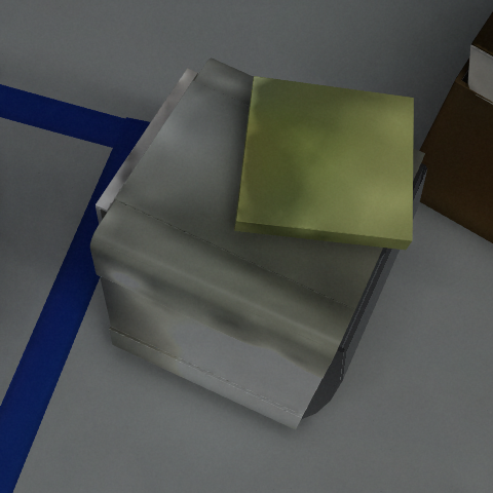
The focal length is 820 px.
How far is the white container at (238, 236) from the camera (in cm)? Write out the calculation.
Real span ≈ 12.7 cm
Opposite edges: (113, 178), (377, 300)
Span in the image = sqrt((377 - 113)^2 + (300 - 178)^2) = 291 px
Distance from the camera = focal length * real span / span in the image = 820 * 12.7 / 291 = 35.8 cm
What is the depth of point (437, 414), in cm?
47.8
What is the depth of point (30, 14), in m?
0.555
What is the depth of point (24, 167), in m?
0.504
